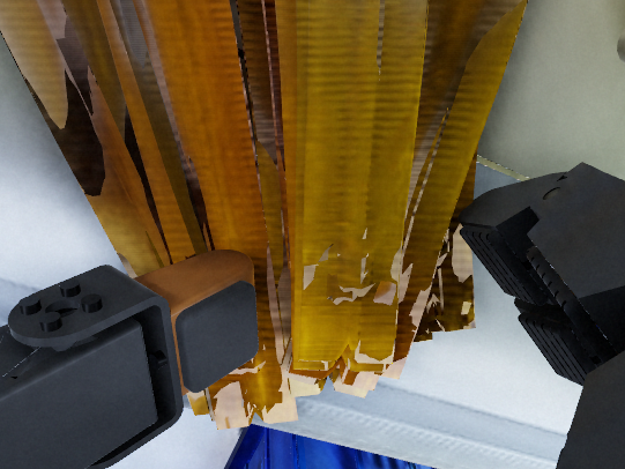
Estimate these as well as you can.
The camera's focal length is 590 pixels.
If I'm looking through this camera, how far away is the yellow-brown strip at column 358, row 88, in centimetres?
12.6 cm.
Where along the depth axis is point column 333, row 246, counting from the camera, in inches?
5.5 in.
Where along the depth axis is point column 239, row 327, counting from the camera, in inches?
5.6 in.
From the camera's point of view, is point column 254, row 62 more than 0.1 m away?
Yes.
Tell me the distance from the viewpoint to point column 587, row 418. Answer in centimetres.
6.0 cm.
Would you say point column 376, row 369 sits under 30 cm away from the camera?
Yes.
